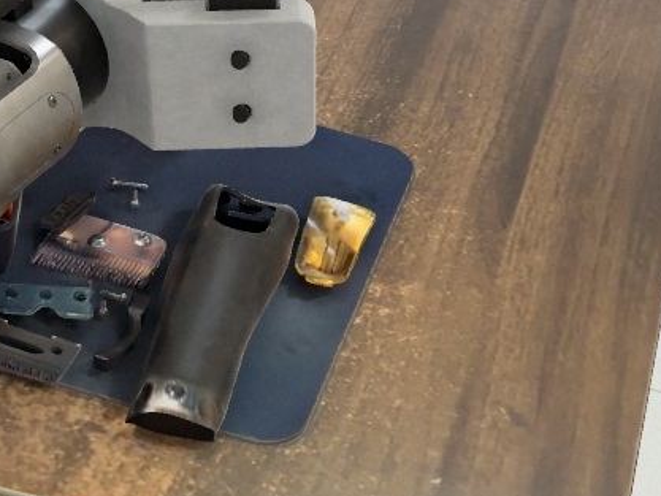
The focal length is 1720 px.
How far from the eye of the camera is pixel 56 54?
0.54 m

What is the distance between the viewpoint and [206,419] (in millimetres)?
600

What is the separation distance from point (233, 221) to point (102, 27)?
0.506 ft

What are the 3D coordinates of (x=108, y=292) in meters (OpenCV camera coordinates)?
(-0.085, 0.017, 0.660)

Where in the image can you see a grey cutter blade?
(27,360)

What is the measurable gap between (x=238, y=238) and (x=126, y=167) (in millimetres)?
92

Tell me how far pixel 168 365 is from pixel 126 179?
14.5 centimetres

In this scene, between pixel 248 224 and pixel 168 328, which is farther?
pixel 248 224

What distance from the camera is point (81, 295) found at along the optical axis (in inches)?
26.03

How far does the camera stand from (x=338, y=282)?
2.247ft

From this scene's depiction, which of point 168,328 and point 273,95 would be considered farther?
point 168,328

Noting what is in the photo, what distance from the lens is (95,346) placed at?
25.11 inches

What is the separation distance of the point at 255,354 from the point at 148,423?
6.3 cm

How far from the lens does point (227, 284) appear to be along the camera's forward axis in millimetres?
648

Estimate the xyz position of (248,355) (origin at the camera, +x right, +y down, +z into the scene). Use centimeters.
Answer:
(-3.1, 4.1, 64.8)

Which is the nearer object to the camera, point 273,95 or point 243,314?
point 273,95

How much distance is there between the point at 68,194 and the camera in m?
0.72

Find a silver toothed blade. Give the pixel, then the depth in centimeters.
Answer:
(113, 257), 68.0 centimeters

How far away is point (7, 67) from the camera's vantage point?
53.0cm

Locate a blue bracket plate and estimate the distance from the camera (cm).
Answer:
[27, 305], 64.2 cm
